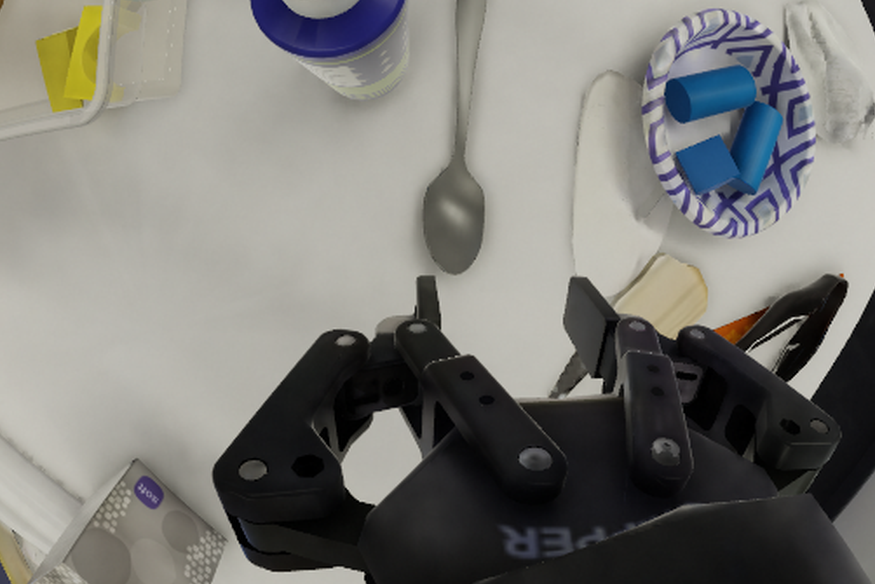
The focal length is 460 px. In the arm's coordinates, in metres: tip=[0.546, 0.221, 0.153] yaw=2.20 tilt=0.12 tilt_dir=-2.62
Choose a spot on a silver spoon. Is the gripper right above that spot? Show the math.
Silver spoon: at (459, 230)
Where the gripper would land: (465, 238)
Offset right in the image ≈ -0.003 m
Offset up in the image ≈ 0.004 m
Image right, in the arm's axes = (cos(yaw), sin(yaw)) = (cos(2.20), sin(2.20)) = (-0.589, 0.808)
Image up, in the arm's axes = (-sin(yaw), cos(yaw)) = (-0.808, -0.589)
Move = offset right × image right + offset up × image up = -0.003 × (-0.589, 0.808) + 0.004 × (-0.808, -0.589) = (-0.001, -0.005) m
New position = tip + move = (0.546, 0.221) + (-0.001, -0.005) = (0.545, 0.216) m
Length of the move = √((-0.001)² + (-0.005)²) = 0.005 m
Lined up (within 0.02 m)? 0.005 < 0.02, so yes
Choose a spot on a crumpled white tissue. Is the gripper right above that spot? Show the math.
Crumpled white tissue: at (849, 103)
Where the gripper would land: (465, 238)
Offset right in the image ≈ 0.304 m
Offset up in the image ≈ 0.126 m
Image right, in the arm's axes = (cos(yaw), sin(yaw)) = (cos(2.20), sin(2.20)) = (-0.589, 0.808)
Image up, in the arm's axes = (-sin(yaw), cos(yaw)) = (-0.808, -0.589)
Move = offset right × image right + offset up × image up = 0.304 × (-0.589, 0.808) + 0.126 × (-0.808, -0.589) = (-0.281, 0.171) m
New position = tip + move = (0.546, 0.221) + (-0.281, 0.171) = (0.265, 0.392) m
Length of the move = √((-0.281)² + 0.171²) = 0.329 m
Lined up (within 0.02 m)? 0.329 ≥ 0.02, so no
